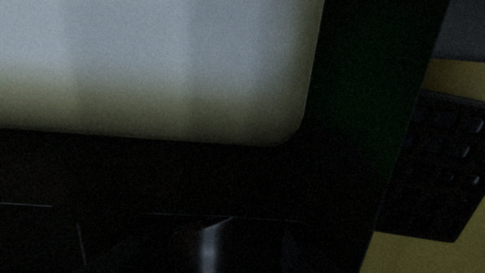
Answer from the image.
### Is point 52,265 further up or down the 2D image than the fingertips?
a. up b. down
b.

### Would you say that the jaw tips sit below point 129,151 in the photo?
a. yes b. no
a.

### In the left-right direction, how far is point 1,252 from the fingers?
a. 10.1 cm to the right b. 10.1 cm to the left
b.

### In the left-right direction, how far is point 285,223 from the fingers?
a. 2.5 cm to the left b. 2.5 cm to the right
b.

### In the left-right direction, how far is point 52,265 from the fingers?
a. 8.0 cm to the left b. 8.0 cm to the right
a.

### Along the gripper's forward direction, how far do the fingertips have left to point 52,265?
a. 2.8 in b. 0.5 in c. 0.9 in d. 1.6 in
b.

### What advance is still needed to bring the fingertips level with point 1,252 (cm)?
1.3 cm.

